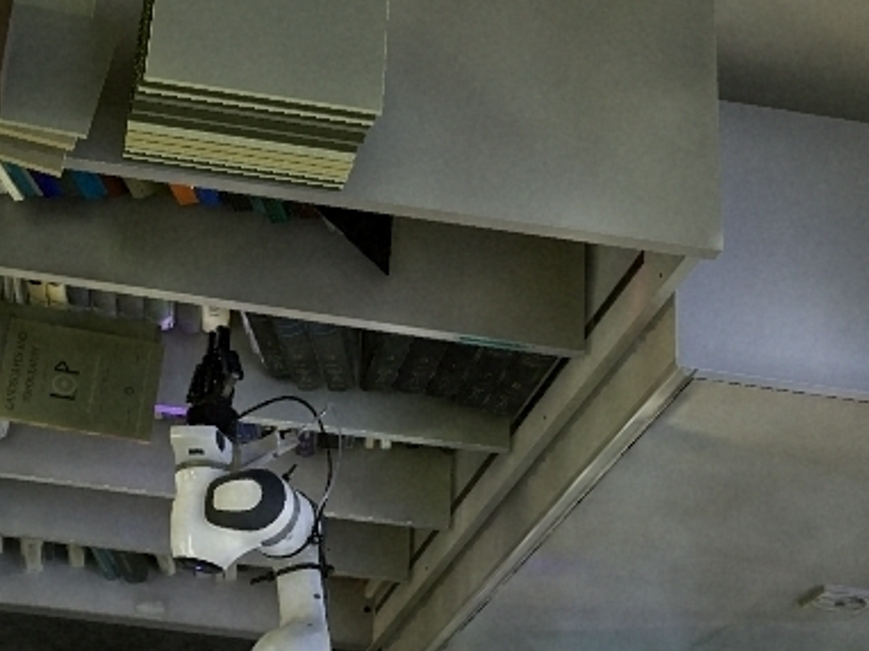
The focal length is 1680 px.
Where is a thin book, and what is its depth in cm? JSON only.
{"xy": [110, 383], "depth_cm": 254.9}
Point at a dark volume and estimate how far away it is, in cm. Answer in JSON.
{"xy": [296, 351], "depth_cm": 250.6}
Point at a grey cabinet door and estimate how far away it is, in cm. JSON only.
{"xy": [763, 497], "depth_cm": 240.8}
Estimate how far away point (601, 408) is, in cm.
232.9
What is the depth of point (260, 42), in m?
1.73
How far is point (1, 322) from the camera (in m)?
2.57
